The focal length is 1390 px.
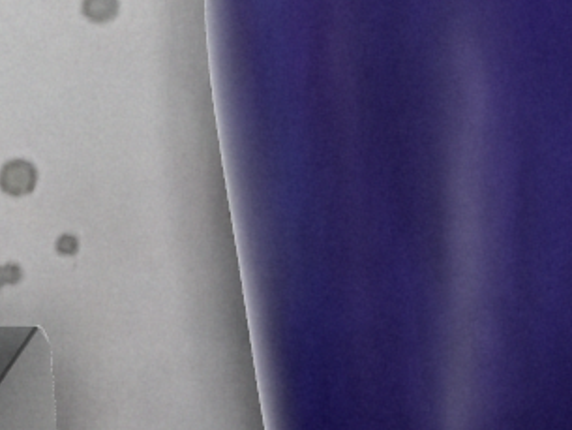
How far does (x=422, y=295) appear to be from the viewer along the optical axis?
8.4cm

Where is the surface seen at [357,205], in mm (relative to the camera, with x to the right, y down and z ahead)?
(4, -1, 85)

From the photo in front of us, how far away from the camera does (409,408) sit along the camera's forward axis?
3.32 inches

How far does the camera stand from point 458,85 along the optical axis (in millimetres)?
84

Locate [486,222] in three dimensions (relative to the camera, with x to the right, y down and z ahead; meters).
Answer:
(0.012, 0.000, 0.084)

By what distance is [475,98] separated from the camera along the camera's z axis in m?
0.08

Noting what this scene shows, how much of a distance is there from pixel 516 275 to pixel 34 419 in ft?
0.11

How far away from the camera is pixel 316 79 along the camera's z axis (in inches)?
3.42

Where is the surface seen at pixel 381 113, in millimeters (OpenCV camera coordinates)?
(6, -6, 85)

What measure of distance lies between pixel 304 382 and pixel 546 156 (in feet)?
0.07

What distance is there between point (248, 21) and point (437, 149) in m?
0.02

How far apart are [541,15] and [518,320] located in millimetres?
19

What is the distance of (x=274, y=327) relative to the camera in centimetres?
9.0

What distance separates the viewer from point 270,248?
0.294ft

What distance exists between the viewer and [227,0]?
0.09 meters

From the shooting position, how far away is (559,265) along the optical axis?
85 mm

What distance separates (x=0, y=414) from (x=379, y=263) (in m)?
0.02
